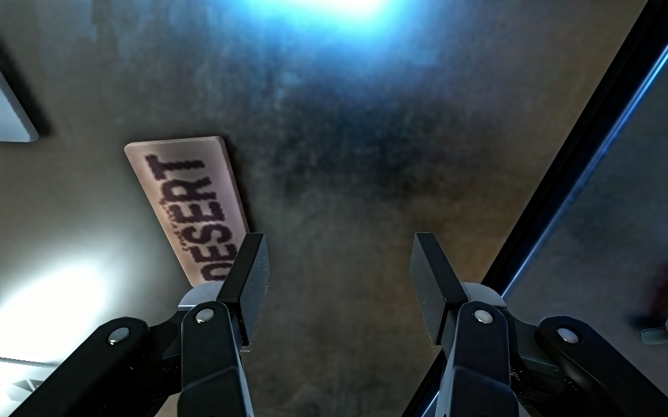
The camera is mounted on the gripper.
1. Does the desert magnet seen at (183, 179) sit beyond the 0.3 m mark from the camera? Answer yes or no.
no
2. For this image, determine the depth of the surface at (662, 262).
around 0.156 m
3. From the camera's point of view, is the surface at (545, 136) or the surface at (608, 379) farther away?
the surface at (545, 136)
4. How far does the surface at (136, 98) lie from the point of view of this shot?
around 0.120 m
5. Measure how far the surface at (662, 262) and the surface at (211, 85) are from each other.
around 0.243 m
